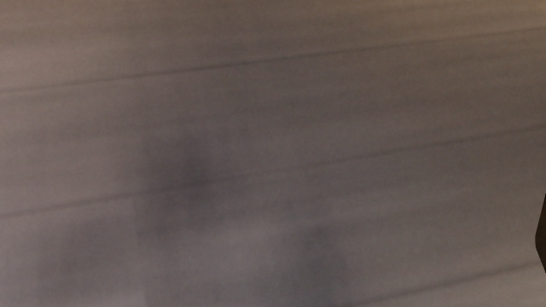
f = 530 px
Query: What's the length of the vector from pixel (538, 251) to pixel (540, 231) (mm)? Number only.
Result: 3
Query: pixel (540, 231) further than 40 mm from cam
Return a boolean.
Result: true
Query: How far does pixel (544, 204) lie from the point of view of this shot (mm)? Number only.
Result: 72
